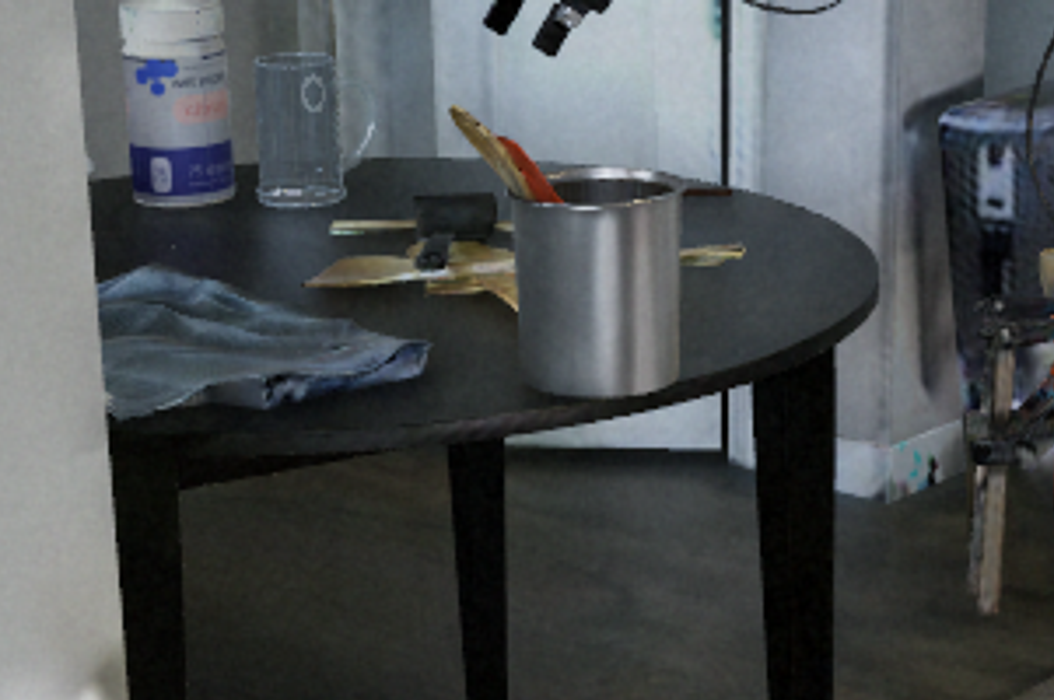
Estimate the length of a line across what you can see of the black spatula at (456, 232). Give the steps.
Physical size ≈ 8.1 cm
Edge pixels: (413, 232), (493, 232)
Size in the image = 493 - 413 = 80 px
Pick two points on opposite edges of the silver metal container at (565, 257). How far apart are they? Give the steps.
Physical size ≈ 13.0 cm
Edge pixels: (515, 283), (678, 283)
Size in the image = 678 - 515 = 163 px
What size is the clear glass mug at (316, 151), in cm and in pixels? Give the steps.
Physical size ≈ 16.8 cm
Edge pixels: (316, 53), (316, 206)
Size in the image = 206 - 53 = 153 px
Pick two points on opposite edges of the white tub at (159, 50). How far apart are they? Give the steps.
Physical size ≈ 10.9 cm
Edge pixels: (126, 105), (230, 98)
Size in the image = sqrt((230 - 126)^2 + (105 - 98)^2) = 104 px
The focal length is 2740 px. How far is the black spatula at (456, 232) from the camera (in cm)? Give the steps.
Distance = focal length * physical size / size in the image = 2740 * 8.1 / 80 = 277.4 cm
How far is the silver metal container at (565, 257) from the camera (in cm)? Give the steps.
Distance = focal length * physical size / size in the image = 2740 * 13.0 / 163 = 218.5 cm
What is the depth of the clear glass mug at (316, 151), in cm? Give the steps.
Distance = focal length * physical size / size in the image = 2740 * 16.8 / 153 = 300.9 cm
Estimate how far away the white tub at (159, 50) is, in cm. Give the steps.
Distance = focal length * physical size / size in the image = 2740 * 10.9 / 104 = 287.2 cm
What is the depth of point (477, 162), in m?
3.080
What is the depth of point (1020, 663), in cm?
363.0
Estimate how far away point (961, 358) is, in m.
3.835
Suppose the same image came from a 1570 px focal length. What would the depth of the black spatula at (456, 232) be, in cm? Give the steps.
Distance = focal length * physical size / size in the image = 1570 * 8.1 / 80 = 159.0 cm
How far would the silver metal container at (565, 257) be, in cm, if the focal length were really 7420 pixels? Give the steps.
Distance = focal length * physical size / size in the image = 7420 * 13.0 / 163 = 591.8 cm
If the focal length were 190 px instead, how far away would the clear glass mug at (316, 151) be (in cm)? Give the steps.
Distance = focal length * physical size / size in the image = 190 * 16.8 / 153 = 20.9 cm
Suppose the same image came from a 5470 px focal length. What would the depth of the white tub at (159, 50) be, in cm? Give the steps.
Distance = focal length * physical size / size in the image = 5470 * 10.9 / 104 = 573.3 cm
